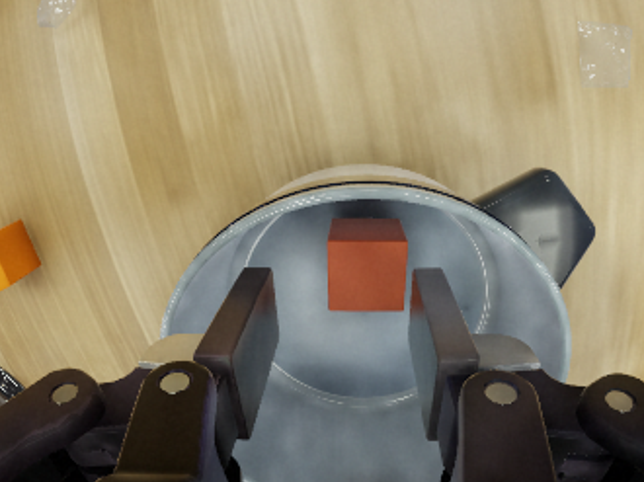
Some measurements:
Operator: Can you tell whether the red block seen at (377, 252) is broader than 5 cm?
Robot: No
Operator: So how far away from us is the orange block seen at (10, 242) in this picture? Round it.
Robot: Maybe 14 cm.
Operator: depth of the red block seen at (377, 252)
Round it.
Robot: The depth is 13 cm.
